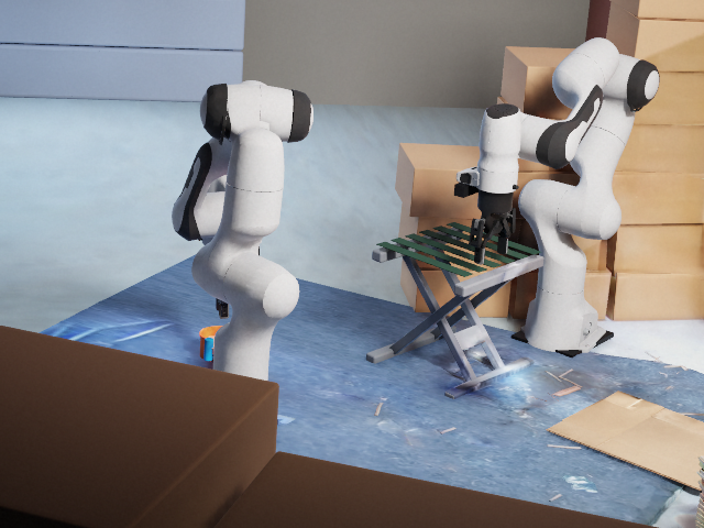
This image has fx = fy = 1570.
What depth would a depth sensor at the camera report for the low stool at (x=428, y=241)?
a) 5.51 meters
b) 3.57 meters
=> b)
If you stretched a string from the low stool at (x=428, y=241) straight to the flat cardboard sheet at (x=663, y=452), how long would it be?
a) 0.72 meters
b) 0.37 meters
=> a)
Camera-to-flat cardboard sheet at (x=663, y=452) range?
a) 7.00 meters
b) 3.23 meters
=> b)
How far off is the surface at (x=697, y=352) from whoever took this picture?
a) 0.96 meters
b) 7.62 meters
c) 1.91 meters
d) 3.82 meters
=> d)
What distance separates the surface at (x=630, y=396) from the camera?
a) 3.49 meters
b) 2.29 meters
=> a)
